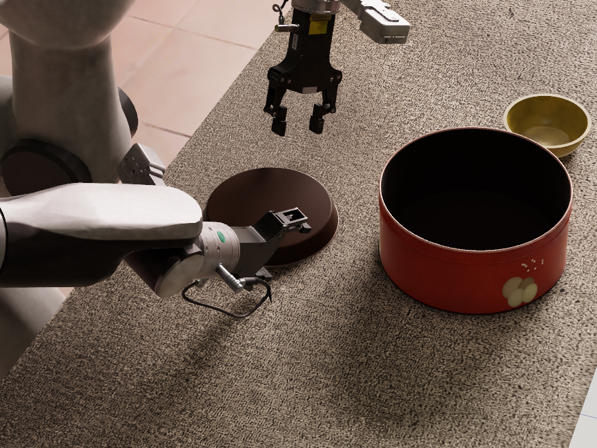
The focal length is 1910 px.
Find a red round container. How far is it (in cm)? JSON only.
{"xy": [467, 208], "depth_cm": 218.5}
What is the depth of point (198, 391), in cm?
197.1
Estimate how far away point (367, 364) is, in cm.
200.1
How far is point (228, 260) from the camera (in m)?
1.909
